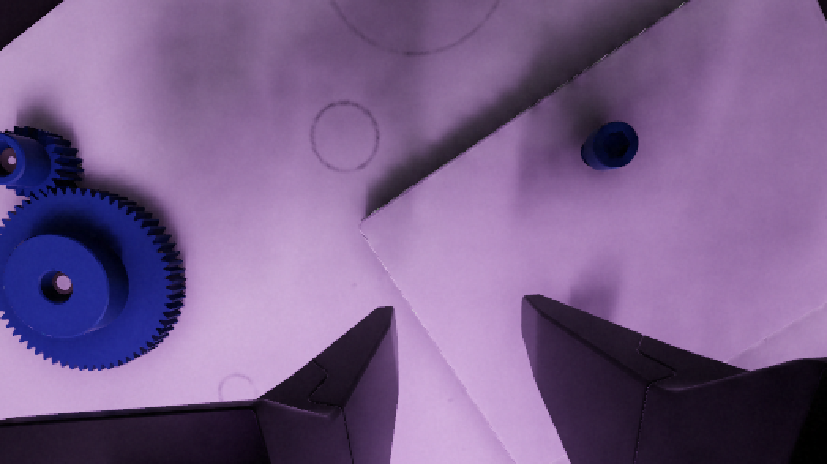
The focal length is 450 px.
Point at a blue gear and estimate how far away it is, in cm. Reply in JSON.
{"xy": [52, 171], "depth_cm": 14.6}
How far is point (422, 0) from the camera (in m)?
0.147
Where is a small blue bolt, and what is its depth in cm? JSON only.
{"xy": [608, 155], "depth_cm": 13.2}
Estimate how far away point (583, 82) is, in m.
0.138
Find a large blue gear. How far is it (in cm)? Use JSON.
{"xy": [52, 229], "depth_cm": 14.9}
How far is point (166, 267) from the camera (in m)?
0.153
